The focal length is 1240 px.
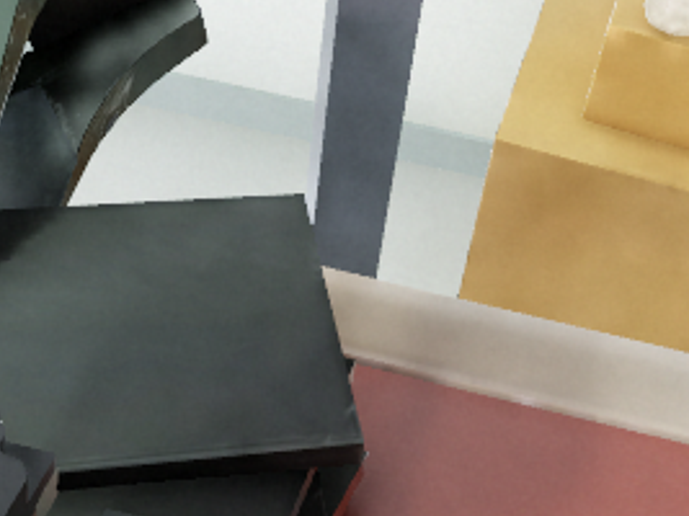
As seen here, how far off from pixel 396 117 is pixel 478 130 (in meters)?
0.976

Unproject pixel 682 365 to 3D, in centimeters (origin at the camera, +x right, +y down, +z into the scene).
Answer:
(10.4, 3.3, 37.7)

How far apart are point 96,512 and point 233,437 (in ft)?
0.110

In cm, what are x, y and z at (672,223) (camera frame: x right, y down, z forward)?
(31.2, -3.3, 117.2)

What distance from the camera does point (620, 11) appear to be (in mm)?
1146

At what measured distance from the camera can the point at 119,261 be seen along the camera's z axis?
31.6cm

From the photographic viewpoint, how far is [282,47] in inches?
63.11

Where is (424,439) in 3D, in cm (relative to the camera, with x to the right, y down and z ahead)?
(2.2, 5.0, 34.2)

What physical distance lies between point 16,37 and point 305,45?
1.307 m

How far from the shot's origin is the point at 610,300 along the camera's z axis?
1.259 metres

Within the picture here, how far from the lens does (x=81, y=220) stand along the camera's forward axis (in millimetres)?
328

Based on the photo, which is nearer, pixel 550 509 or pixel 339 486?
pixel 339 486

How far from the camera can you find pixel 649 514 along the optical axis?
13.01 inches

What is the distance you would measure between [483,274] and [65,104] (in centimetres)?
94.3

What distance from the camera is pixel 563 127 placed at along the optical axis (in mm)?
1193

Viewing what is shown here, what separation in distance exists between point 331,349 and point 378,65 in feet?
1.179

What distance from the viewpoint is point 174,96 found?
1.680 metres

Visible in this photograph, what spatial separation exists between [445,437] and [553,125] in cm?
88.7

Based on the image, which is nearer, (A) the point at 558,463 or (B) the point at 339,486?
(B) the point at 339,486

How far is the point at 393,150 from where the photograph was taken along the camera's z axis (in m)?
0.681
